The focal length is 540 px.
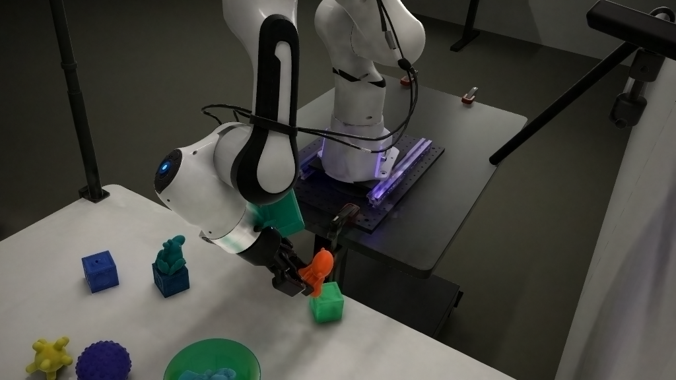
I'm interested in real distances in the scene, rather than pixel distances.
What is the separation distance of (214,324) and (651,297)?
774 mm

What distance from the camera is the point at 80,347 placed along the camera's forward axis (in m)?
0.980

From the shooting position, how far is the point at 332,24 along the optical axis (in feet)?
3.632

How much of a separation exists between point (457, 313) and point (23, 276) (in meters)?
1.562

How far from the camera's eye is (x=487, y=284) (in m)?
2.310

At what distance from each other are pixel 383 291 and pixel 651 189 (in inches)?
36.00

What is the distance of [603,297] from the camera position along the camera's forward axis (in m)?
1.517

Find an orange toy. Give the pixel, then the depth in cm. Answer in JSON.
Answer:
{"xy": [318, 272], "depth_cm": 95.6}

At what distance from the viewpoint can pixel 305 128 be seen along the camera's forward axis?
790 mm

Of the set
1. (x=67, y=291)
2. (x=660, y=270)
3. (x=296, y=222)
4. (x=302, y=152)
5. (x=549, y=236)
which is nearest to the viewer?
(x=296, y=222)

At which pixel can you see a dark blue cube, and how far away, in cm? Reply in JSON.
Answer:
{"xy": [178, 280], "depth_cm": 109.3}

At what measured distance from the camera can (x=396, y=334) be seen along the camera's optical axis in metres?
1.072

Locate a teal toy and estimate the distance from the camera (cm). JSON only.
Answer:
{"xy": [173, 247], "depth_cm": 106.3}

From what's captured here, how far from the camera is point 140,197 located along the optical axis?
4.477ft

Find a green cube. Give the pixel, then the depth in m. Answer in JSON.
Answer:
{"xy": [320, 309], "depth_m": 1.056}

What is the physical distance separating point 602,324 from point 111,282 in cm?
112.7

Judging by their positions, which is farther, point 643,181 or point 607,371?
point 643,181

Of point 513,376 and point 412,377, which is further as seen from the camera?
point 513,376

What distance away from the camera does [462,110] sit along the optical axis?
5.733 feet

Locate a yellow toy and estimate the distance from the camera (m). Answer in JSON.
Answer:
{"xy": [49, 359], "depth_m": 0.898}

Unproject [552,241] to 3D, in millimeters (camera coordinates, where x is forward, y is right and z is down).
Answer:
(2598, 1028, 249)

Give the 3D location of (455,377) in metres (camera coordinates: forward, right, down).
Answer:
(1.000, 0.218, 0.347)
